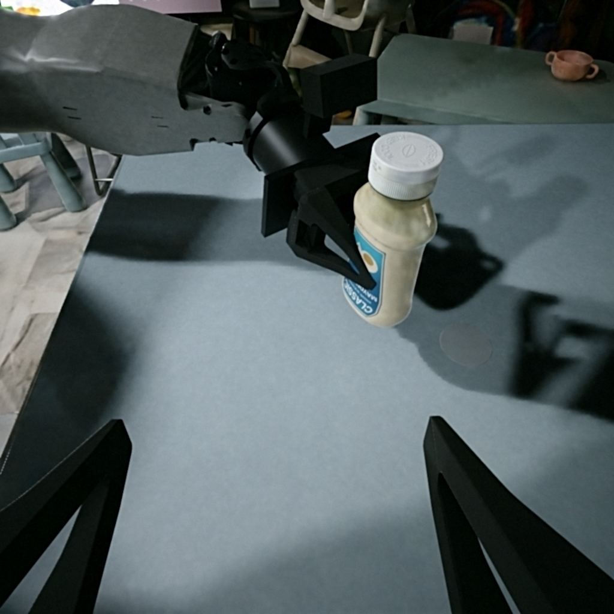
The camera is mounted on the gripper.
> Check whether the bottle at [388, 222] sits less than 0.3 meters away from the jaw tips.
Yes.
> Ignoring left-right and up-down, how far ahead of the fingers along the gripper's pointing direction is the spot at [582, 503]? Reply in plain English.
Close to 0.080 meters.
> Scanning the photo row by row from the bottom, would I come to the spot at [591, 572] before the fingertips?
Yes.
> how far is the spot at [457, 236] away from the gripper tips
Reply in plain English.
Looks like 0.413 meters.
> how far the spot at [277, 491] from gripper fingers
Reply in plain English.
The gap is 0.205 meters.
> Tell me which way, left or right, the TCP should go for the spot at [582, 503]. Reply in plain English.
I'm going with right.
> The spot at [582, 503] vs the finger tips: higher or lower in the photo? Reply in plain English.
The spot at [582, 503] is lower in the photo.
